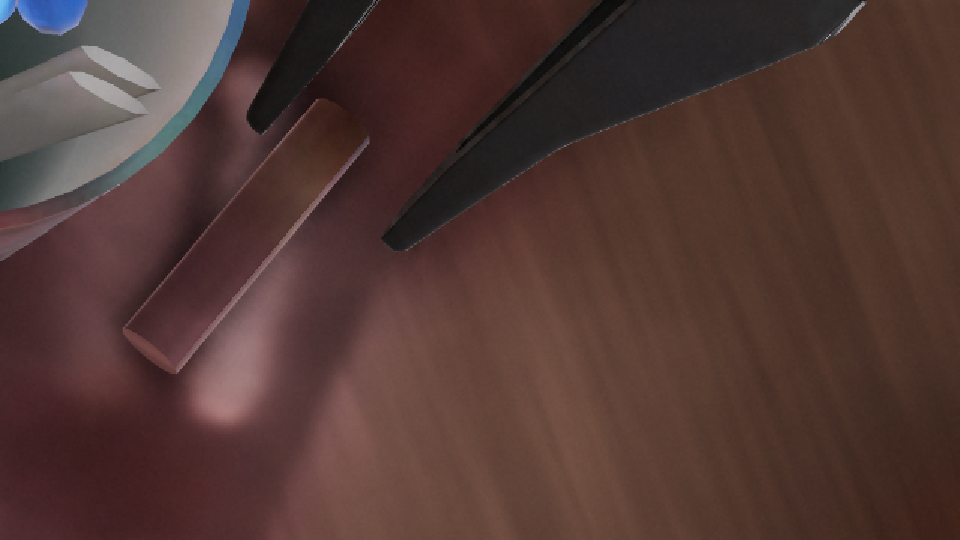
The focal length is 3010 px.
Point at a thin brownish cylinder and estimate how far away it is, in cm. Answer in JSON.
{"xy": [282, 179], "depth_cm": 43.2}
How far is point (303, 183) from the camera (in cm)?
43.3
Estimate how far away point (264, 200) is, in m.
0.43
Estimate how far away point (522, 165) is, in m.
0.40
